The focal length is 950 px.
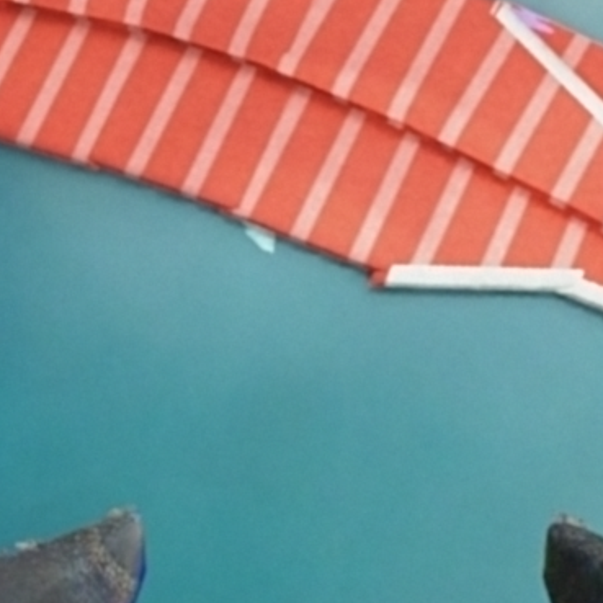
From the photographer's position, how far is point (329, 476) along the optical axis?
0.358 metres

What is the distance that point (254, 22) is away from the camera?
0.414 m

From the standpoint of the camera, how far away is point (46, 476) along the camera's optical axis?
0.364m

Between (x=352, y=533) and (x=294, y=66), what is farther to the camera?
(x=294, y=66)

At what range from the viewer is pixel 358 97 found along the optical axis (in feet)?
1.311

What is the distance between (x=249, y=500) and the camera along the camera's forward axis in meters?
0.357

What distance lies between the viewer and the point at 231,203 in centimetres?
39.4

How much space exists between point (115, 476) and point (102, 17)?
201 millimetres

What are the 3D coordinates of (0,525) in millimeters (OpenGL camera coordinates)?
(-112, -83, -359)

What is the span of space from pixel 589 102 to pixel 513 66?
0.035 metres

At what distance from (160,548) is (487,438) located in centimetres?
12.9

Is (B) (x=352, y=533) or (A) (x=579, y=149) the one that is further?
(A) (x=579, y=149)

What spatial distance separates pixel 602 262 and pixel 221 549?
0.186 metres

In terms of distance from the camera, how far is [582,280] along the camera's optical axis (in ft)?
1.226

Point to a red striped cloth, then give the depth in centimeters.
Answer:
(169,31), 41.7 centimeters

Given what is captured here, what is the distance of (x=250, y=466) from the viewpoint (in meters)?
0.361

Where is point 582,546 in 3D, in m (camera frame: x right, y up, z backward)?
(0.042, -0.036, -0.138)
